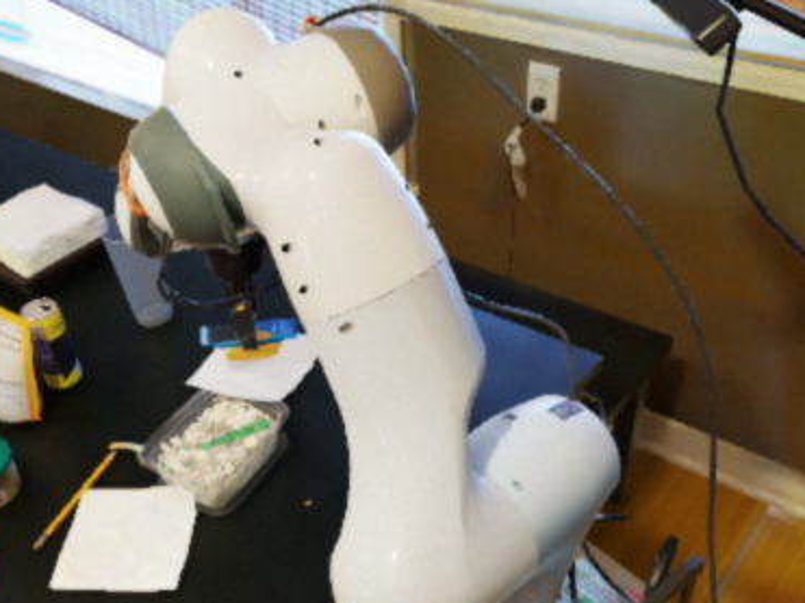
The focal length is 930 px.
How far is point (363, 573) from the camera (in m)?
0.622
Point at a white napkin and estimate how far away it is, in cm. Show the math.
Pixel: (113, 554)
Endpoints: (67, 537), (190, 537)
Size in the image = 190 - 67 = 123 px
True size ≈ 16.6 cm
Depth = focal length × true size / size in the image = 930 × 16.6 / 123 = 125.5 cm
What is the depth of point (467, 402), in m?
0.622
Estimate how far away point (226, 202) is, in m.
0.642
